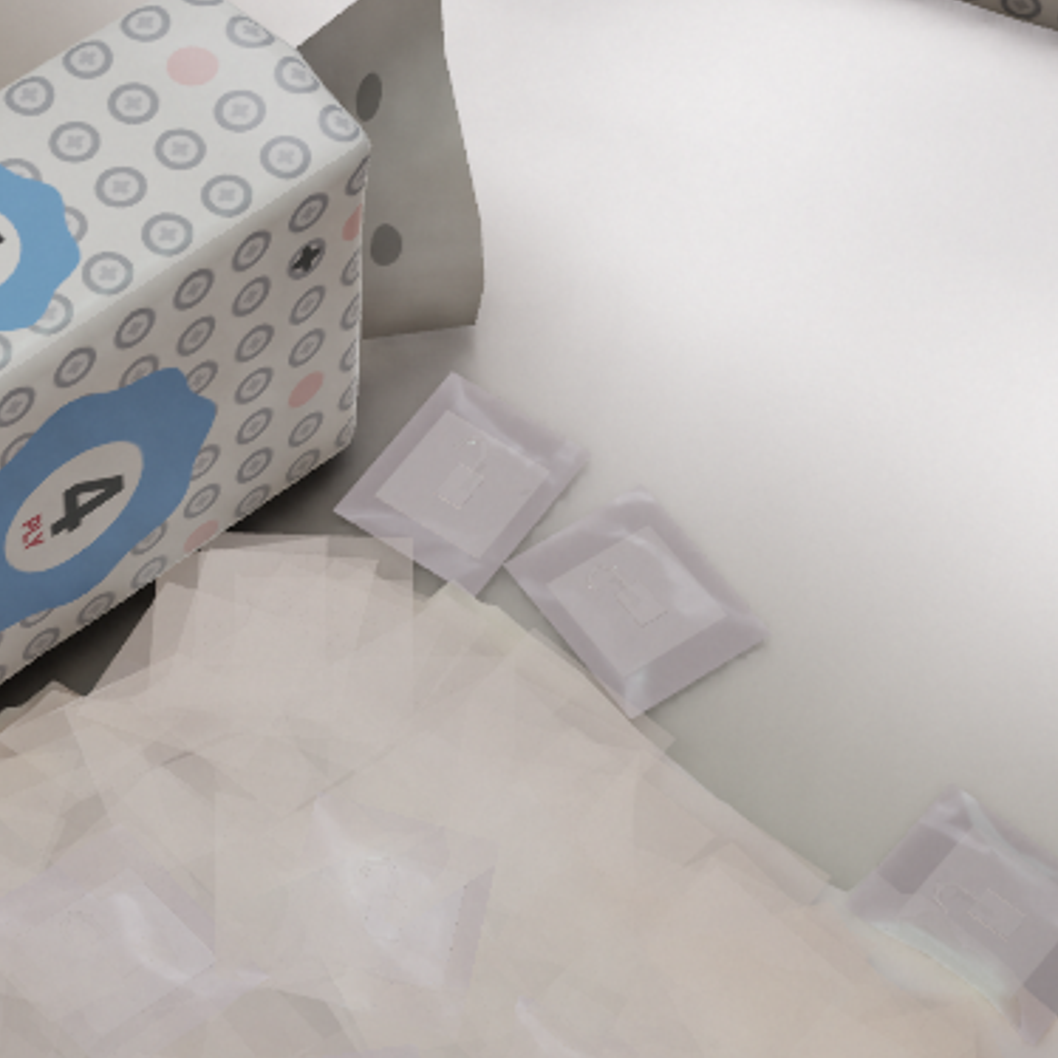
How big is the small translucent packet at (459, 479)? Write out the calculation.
True span: about 5.3 cm
Edge pixels: (402, 432), (525, 534)
Apparent span = sqrt((525 - 402)^2 + (534 - 432)^2) = 160 px
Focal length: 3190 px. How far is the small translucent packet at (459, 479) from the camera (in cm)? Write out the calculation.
Distance = focal length * true span / apparent span = 3190 * 5.3 / 160 = 105.7 cm
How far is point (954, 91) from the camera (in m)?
1.089
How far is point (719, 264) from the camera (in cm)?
105.4
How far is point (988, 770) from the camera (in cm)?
95.5
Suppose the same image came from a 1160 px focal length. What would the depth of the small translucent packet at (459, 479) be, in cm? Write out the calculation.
Distance = focal length * true span / apparent span = 1160 * 5.3 / 160 = 38.4 cm
